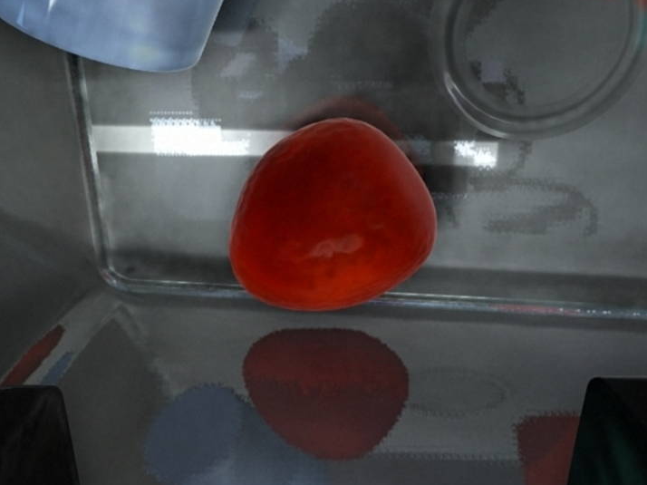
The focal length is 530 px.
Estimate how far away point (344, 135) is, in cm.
10.3
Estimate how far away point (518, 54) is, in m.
0.11
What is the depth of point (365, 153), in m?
0.10
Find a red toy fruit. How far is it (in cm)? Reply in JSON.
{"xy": [363, 213], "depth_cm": 9.4}
